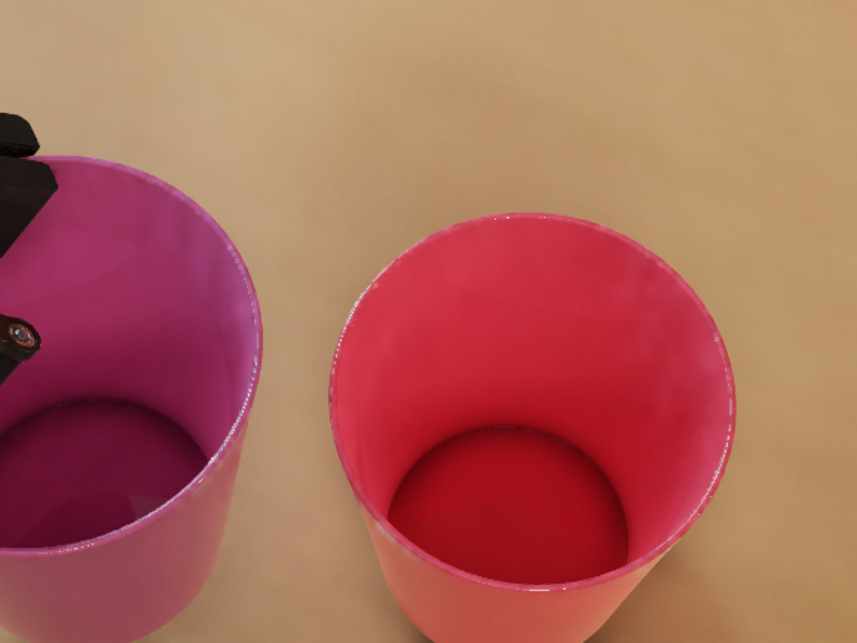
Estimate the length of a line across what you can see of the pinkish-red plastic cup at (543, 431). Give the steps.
True size: about 7.9 cm
Edge pixels: (463, 221), (613, 613)
Size in the image = sqrt((613 - 463)^2 + (613 - 221)^2) = 420 px
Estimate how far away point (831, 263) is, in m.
0.58
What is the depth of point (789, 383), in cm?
56.4
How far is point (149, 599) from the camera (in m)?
0.47
